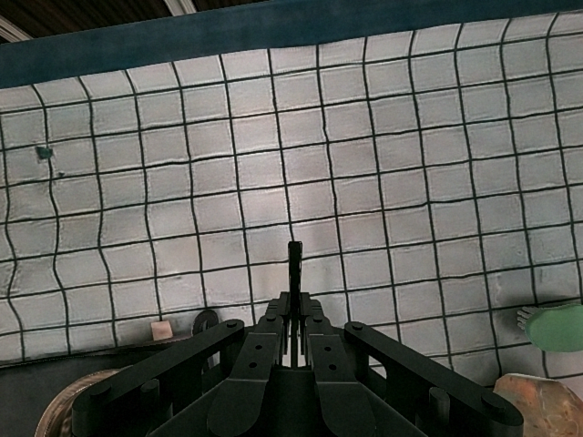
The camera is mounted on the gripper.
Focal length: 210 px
estimated 3D distance, the spot at pixel x=342, y=376 to the black spoon near x=293, y=281 (inches): 3
estimated 3D distance, the green brush near x=563, y=333 to the spot at pixel x=92, y=381 (inches): 16
estimated 3D distance, the spot at pixel x=299, y=424 to the spot at pixel x=560, y=388 (inches): 11
estimated 3D distance, the spot at pixel x=536, y=331 to the spot at pixel x=15, y=66 (inches): 22
the black spoon near x=293, y=281 camera depth (inches): 6
closest to lens, the green brush near x=563, y=333 or the spot at pixel x=342, y=376: spot at pixel x=342, y=376
